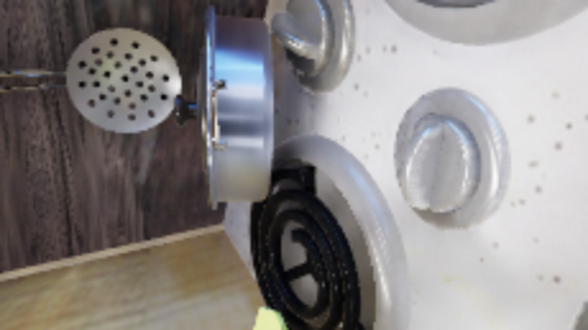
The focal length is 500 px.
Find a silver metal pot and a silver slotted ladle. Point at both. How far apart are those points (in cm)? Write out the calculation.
Silver metal pot: at (251, 67), depth: about 20.6 cm
Silver slotted ladle: at (72, 83), depth: about 22.2 cm
Difference across the image: about 8.3 cm
Depth difference = 22.2 - 20.6 = 1.6 cm
Straight-line distance = sqrt(difference across the image^2 + depth difference^2) = sqrt(8.3^2 + 1.6^2) = 8.5 cm
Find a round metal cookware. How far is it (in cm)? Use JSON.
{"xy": [182, 108], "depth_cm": 23.5}
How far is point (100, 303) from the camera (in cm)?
30.7
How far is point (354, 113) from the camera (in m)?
0.232
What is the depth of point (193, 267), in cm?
34.7
